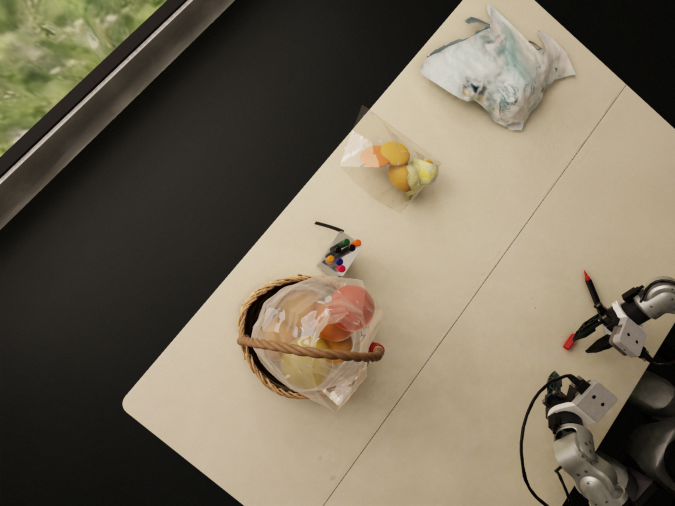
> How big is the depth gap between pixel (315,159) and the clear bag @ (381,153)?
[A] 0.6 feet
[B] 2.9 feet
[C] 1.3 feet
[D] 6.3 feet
[B]
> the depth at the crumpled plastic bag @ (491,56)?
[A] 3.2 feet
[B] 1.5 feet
[A]
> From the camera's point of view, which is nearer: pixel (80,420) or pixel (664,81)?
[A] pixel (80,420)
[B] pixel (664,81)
[A]
